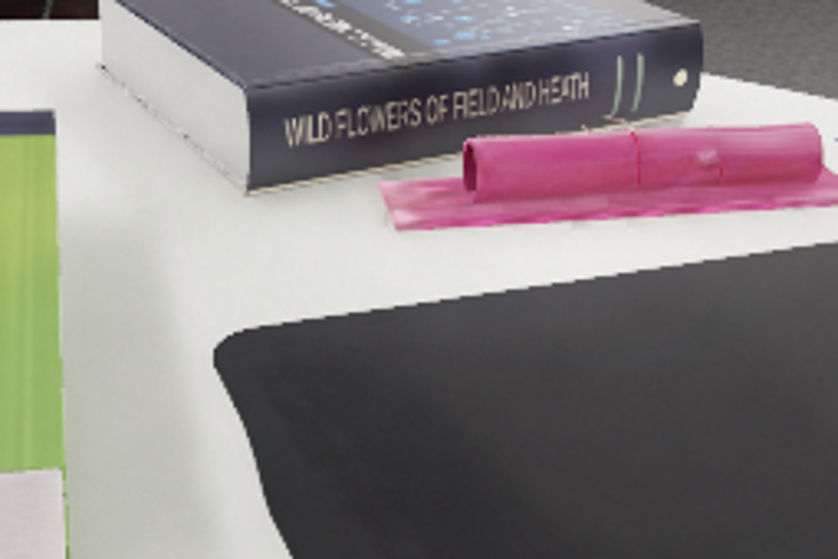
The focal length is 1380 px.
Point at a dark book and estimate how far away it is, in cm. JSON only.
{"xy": [369, 97], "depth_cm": 58.3}
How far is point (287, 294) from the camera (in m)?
0.497
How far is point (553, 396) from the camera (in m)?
0.431
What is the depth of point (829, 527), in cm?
37.2
